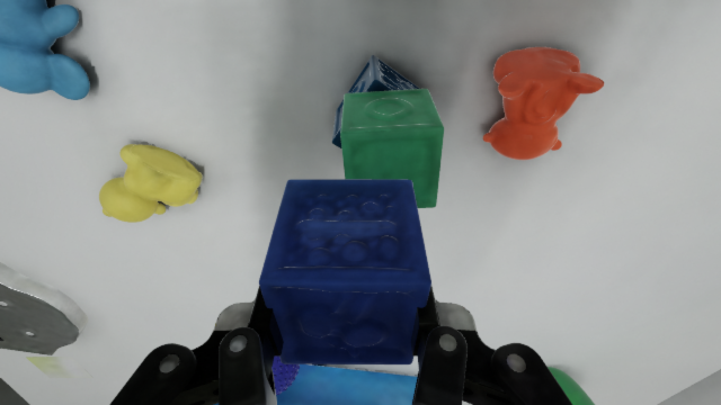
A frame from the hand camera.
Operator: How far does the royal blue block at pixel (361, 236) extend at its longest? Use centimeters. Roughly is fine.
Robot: Around 7 centimeters long.
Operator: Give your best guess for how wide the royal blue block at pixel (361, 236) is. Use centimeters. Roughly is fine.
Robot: Just about 5 centimeters.
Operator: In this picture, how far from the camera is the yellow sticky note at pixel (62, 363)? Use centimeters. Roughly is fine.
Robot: 56 centimeters from the camera.
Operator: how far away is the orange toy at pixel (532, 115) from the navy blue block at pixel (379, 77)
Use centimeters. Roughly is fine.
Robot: Straight line: 11 centimeters.
